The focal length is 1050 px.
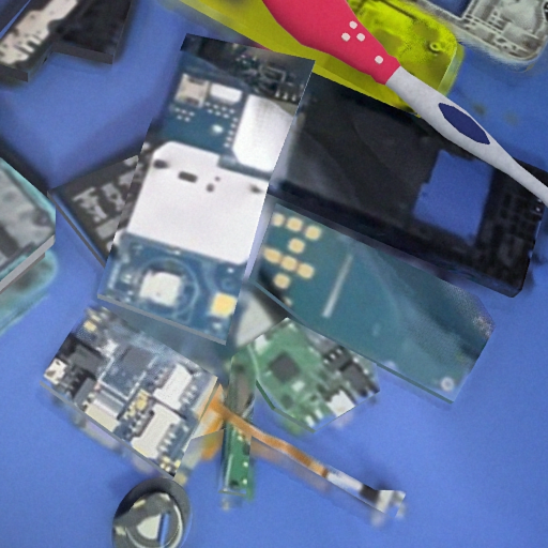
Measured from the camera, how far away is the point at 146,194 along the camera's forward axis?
340 mm

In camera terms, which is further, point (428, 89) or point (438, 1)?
point (438, 1)

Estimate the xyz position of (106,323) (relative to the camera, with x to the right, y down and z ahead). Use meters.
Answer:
(-0.052, 0.015, 0.324)

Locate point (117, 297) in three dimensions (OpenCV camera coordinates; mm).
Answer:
(-49, 7, 325)

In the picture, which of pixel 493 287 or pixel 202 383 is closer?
pixel 202 383

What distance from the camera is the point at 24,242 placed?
1.035 feet

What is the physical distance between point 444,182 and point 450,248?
2.5 cm

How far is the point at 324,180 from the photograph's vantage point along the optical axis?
1.173 feet

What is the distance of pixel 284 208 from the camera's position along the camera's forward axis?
0.355 m

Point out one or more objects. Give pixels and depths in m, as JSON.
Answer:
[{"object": "teal circuit board", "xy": [437, 360], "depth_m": 0.345}, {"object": "green circuit board", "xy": [334, 383], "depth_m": 0.334}, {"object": "small circuit board", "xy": [160, 385], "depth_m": 0.320}, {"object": "pink white toothbrush", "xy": [322, 25], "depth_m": 0.367}]

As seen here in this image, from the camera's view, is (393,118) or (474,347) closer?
(474,347)

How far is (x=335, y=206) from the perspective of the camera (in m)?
0.354

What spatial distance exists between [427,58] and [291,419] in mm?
148

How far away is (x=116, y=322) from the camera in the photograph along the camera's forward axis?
325 mm

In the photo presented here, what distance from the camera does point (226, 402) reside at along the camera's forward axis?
0.323 meters

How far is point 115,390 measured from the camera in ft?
1.040

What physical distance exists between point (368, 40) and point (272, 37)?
0.035 metres

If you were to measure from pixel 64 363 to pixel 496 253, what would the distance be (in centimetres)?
15.0
